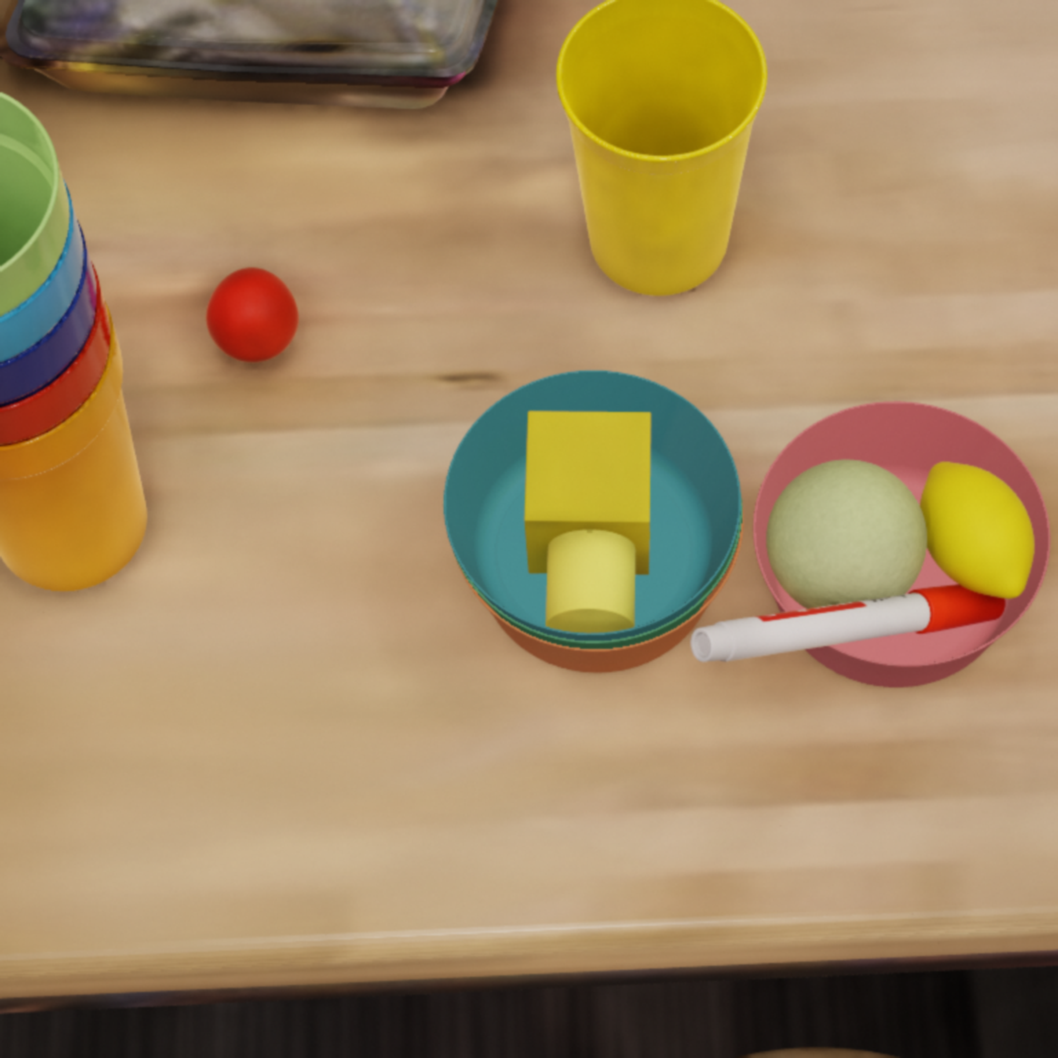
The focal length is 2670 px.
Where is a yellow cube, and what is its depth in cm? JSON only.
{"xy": [579, 489], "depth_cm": 106.9}
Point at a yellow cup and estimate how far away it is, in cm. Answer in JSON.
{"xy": [675, 160], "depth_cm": 107.1}
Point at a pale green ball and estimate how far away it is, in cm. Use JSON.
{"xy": [849, 529], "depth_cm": 105.9}
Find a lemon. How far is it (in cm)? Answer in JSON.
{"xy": [993, 531], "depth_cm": 107.0}
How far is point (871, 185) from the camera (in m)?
1.212
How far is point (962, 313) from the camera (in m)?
1.181
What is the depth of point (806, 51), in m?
1.246
